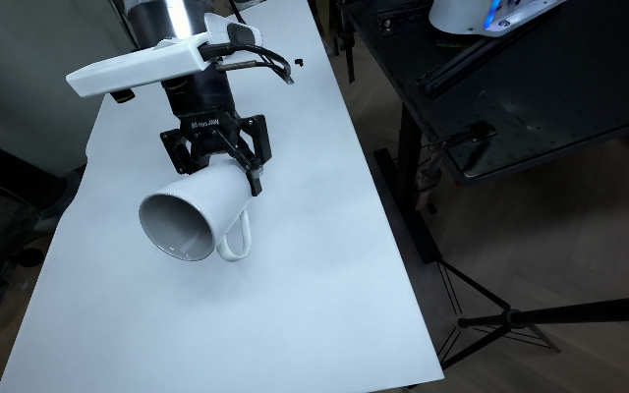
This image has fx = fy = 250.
**Question:** Which is farther away in this picture, the spot at (20, 32) or the white mug located at (179, 227)? Format: JSON
**Answer:** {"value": "spot at (20, 32)"}

**Question:** How far from the camera would you say the spot at (193, 19) is? Use centimetres. Format: JSON
**Answer:** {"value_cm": 25.1}

**Question:** Depth of the spot at (611, 201) from the viewer? Use centimetres. Format: JSON
**Answer:** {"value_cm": 100.5}

